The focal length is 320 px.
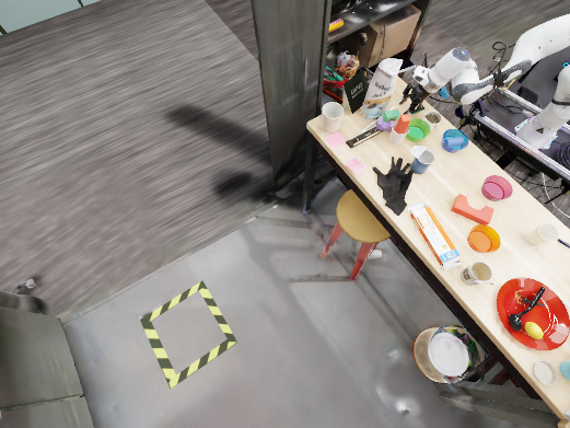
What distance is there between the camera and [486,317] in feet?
3.832

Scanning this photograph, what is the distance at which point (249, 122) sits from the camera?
113.40 inches

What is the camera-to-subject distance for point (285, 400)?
76.38 inches

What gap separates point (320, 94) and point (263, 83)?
534mm

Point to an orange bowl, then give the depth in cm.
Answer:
[486,236], 129.9 cm

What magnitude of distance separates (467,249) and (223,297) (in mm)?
1563

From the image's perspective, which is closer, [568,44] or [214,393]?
[568,44]

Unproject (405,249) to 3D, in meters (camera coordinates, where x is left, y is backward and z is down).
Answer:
(-0.528, -1.384, 0.154)

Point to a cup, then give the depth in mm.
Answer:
(546, 231), 1258 mm

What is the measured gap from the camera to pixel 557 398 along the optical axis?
1058mm

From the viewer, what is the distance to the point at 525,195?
54.39 inches

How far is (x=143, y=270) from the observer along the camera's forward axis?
2303 mm

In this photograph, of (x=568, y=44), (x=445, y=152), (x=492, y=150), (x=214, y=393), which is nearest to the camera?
(x=568, y=44)

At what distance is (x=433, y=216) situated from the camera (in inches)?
51.67

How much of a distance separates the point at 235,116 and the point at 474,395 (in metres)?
2.648

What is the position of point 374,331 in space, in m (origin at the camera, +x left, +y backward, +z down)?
(-0.596, -2.099, 0.780)

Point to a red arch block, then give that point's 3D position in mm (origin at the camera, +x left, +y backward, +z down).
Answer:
[462, 206], at (-746, -1321, -32)

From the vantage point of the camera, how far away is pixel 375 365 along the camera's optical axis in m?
2.012

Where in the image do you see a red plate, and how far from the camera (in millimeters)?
(511, 291), 1200 millimeters

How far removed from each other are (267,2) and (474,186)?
45.63 inches

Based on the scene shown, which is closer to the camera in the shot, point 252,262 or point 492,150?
point 252,262
